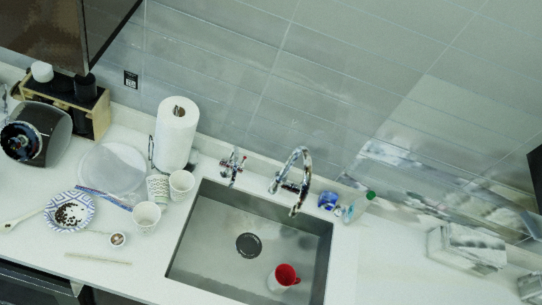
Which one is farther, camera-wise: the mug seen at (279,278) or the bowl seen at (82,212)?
mug
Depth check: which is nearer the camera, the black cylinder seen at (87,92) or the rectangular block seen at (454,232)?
black cylinder
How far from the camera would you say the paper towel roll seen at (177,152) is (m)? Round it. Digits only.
1.4
